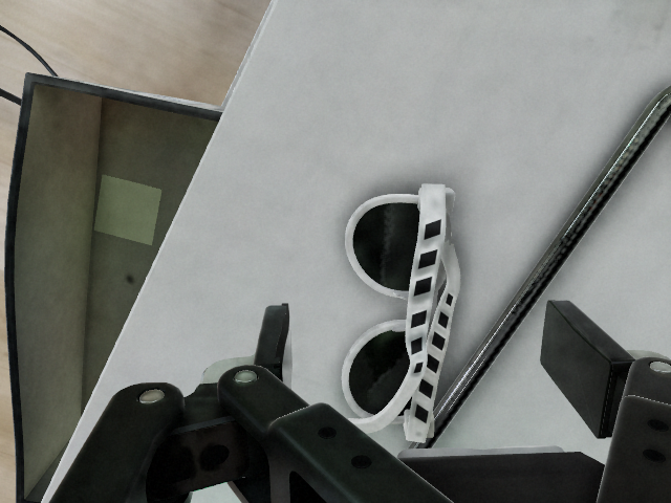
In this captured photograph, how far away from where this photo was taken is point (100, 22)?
0.77 m

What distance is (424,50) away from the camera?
221 mm

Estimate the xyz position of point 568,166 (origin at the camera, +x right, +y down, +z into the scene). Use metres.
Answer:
(0.101, -0.037, 0.237)

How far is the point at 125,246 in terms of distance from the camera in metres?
0.46

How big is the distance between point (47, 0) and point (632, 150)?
0.81 metres

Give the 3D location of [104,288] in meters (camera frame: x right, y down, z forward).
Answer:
(-0.197, 0.032, 0.465)

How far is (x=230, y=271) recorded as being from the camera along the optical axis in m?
0.25

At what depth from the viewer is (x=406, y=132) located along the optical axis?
231 millimetres

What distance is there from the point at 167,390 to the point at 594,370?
100mm

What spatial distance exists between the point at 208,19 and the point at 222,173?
626 millimetres

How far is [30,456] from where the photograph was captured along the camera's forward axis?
1.323 ft

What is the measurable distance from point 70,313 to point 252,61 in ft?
1.02

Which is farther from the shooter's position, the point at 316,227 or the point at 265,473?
the point at 316,227

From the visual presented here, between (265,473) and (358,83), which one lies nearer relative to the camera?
(265,473)

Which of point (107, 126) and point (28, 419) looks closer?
point (28, 419)

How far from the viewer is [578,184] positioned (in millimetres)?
240

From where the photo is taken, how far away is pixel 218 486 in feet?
0.95
